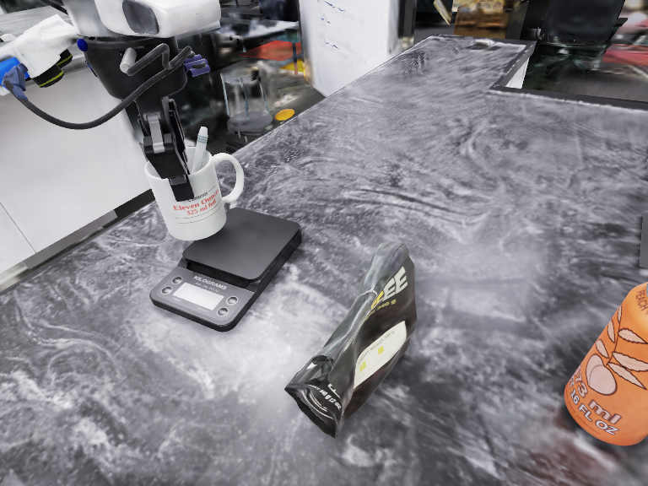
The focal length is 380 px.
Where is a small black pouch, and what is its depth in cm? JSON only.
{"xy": [348, 369], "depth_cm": 31.2}
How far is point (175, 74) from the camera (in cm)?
35.8
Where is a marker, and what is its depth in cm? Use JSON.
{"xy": [201, 136], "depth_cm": 47.9}
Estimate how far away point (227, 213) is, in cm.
59.2
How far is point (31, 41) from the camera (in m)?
0.286
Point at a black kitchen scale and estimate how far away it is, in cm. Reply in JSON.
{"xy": [209, 271], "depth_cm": 52.0}
